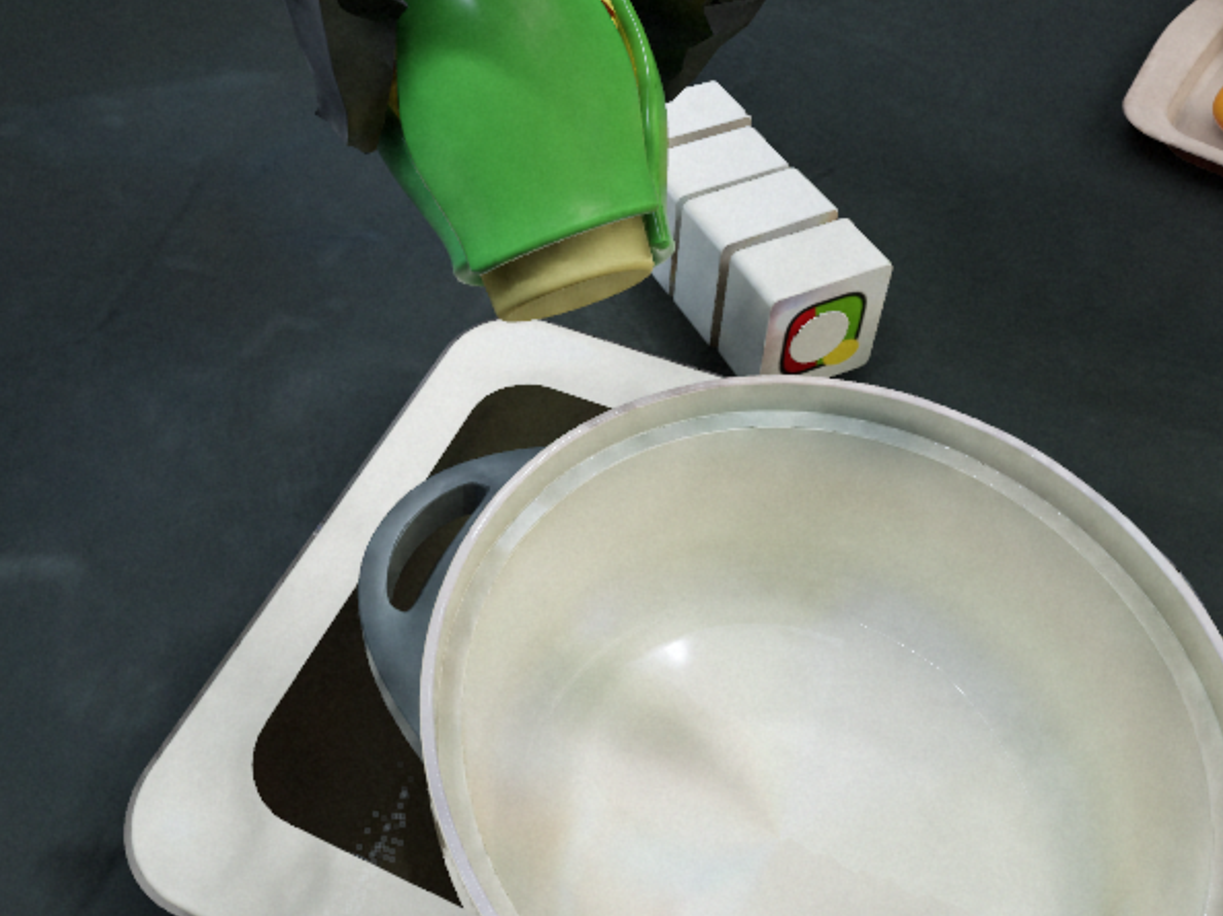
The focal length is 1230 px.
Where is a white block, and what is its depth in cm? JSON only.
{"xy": [799, 328], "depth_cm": 31.6}
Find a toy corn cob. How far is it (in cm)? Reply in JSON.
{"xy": [523, 132], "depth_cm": 16.4}
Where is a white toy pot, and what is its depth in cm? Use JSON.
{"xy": [1020, 781], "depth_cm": 21.9}
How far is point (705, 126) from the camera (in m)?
0.36
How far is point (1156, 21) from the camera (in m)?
0.47
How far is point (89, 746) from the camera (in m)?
0.26
